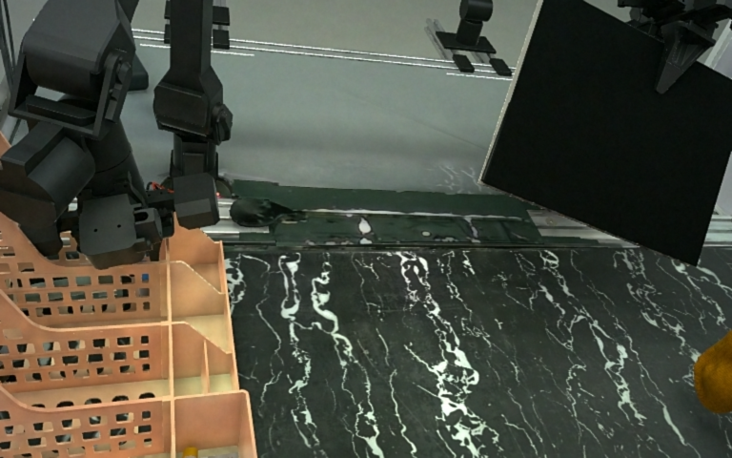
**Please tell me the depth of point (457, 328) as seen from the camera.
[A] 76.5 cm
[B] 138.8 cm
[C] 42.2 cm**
[A]

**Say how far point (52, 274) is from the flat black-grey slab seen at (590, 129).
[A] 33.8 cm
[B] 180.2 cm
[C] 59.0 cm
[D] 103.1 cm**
[C]

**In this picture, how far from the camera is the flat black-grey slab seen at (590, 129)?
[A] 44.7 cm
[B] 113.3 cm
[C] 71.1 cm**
[C]

